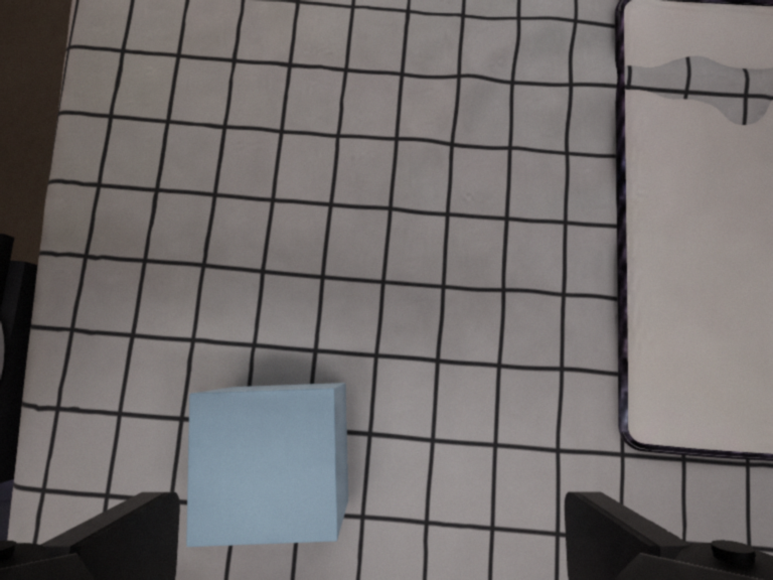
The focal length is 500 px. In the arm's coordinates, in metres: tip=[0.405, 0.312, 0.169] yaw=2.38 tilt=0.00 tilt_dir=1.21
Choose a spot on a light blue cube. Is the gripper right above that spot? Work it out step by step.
Light blue cube: at (280, 437)
Where the gripper would land: (380, 427)
Offset right in the image ~ -0.047 m
Offset up in the image ~ 0.003 m
Image right, in the arm's axes = (cos(yaw), sin(yaw)) = (cos(2.38), sin(2.38)) = (-0.724, 0.690)
Image up, in the arm's axes = (-sin(yaw), cos(yaw)) = (-0.690, -0.724)
Move = offset right * image right + offset up * image up = -0.047 * (-0.724, 0.690) + 0.003 * (-0.690, -0.724) = (0.032, -0.035) m
New position = tip + move = (0.405, 0.312) + (0.032, -0.035) = (0.437, 0.277) m
Distance to move = sqrt(0.032**2 + (-0.035)**2) = 0.047 m
Lined up (within 0.02 m)? 0.047 >= 0.02, so no
